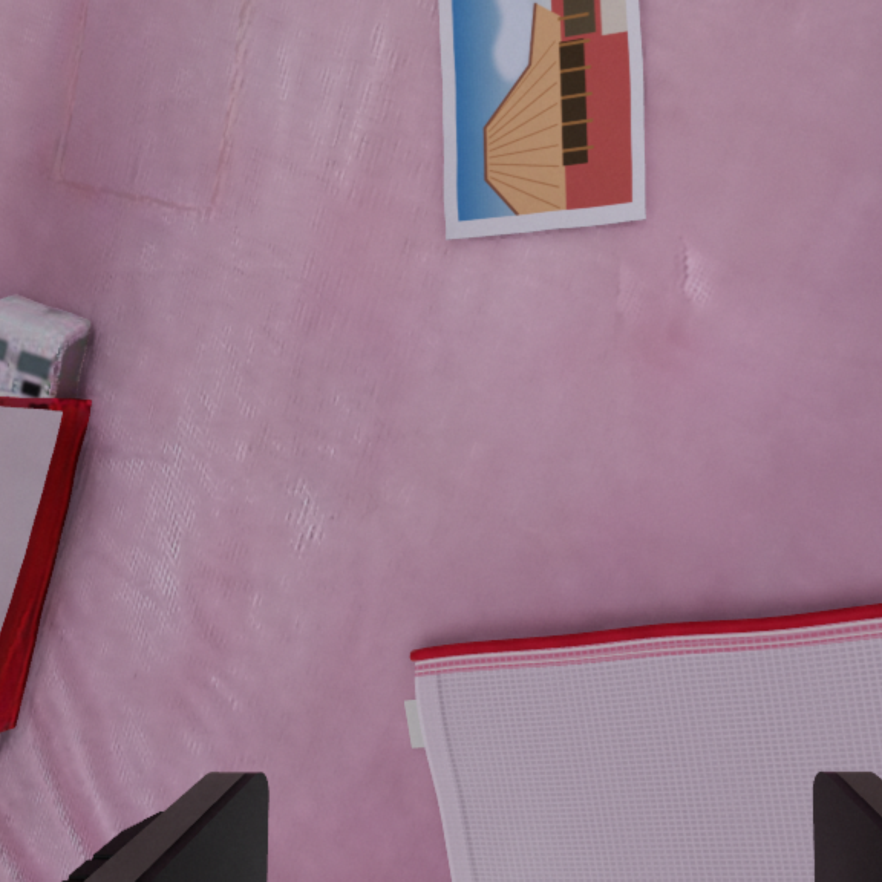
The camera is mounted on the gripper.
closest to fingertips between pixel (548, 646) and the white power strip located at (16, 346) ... pixel (548, 646)
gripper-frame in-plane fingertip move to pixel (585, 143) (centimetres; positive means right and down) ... (2.0, -20.0)
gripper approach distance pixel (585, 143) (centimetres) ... 19.7
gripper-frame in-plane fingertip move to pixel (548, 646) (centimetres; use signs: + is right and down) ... (0.4, 2.8)
